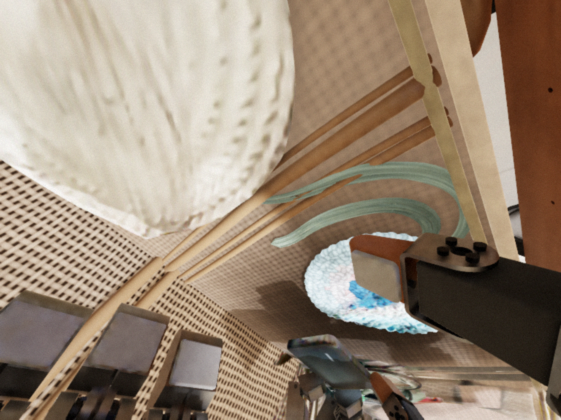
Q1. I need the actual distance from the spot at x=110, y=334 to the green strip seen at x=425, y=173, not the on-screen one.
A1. roughly 235 mm

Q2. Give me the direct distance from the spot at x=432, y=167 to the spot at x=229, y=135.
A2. roughly 169 mm

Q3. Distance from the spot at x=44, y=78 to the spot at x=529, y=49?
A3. roughly 419 mm

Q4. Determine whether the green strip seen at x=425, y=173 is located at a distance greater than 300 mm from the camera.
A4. no

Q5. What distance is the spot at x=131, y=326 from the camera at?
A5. roughly 106 mm

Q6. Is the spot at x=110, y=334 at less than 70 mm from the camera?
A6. no

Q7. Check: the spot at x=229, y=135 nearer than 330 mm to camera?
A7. yes

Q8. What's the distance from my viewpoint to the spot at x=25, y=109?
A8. roughly 184 mm

